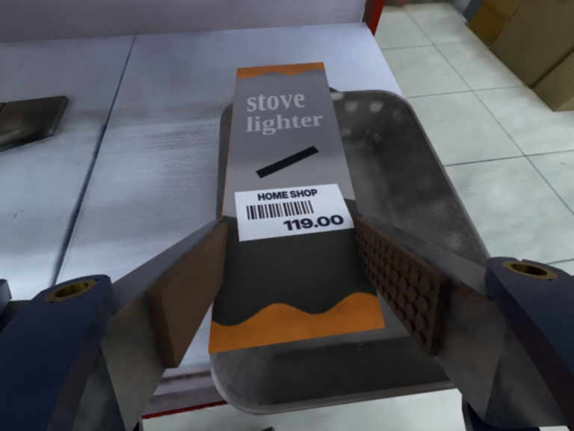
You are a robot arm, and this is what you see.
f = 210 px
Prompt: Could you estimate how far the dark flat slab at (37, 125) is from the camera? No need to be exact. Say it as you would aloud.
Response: Thirty-two centimetres.

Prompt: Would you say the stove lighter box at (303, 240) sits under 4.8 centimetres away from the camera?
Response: Nope.

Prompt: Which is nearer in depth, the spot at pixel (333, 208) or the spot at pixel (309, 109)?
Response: The spot at pixel (333, 208).

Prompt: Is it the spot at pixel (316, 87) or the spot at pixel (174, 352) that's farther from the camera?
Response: The spot at pixel (316, 87).

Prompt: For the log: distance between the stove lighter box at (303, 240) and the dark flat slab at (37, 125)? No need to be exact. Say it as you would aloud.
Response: Forty-eight centimetres.

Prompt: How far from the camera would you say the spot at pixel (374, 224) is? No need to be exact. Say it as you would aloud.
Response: Eight centimetres.

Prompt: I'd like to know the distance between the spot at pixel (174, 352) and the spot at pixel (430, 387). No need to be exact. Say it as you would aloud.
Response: Eighteen centimetres.

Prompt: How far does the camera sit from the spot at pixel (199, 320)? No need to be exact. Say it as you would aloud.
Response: Six centimetres.

